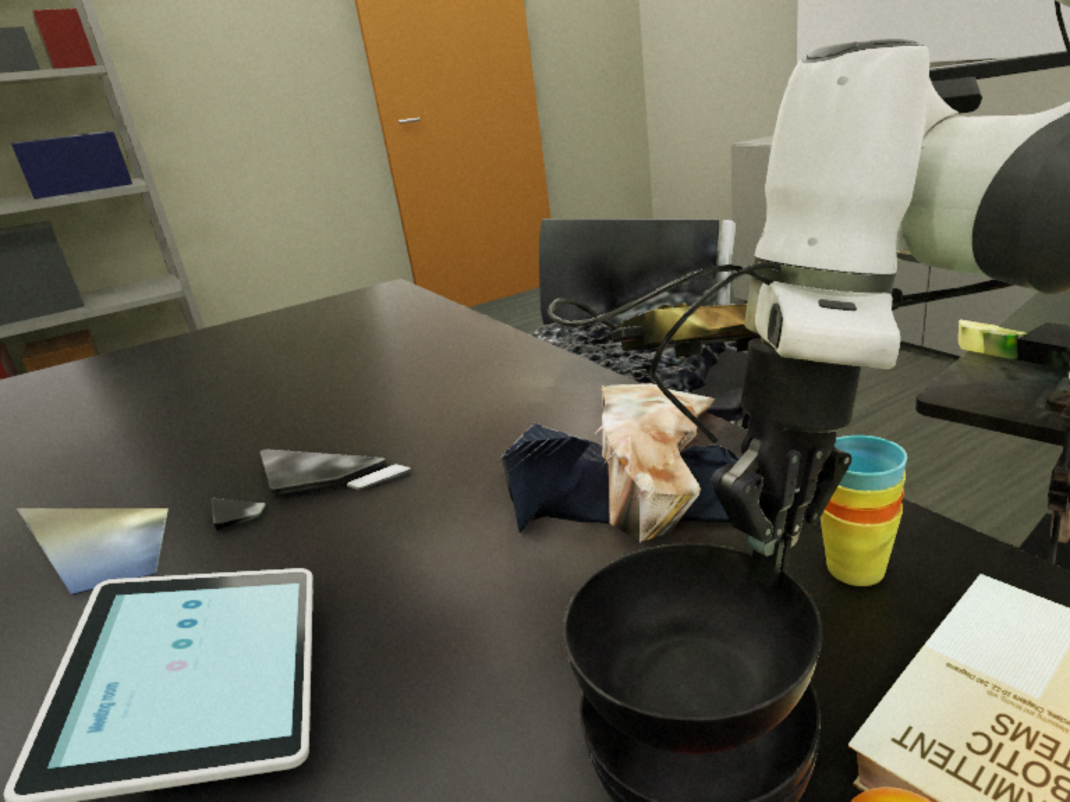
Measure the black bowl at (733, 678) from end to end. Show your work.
True span ≈ 16.8 cm
Edges: (565, 648), (820, 648)
Span in pixels = 820 − 565 = 255 px
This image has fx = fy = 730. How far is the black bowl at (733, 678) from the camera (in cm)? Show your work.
Distance = focal length × true span / span in pixels = 730 × 16.8 / 255 = 48.1 cm
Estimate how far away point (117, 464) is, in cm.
114.0
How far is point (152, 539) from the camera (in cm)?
93.2
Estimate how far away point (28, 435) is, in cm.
127.7
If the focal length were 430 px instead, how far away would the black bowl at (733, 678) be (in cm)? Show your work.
Distance = focal length × true span / span in pixels = 430 × 16.8 / 255 = 28.3 cm
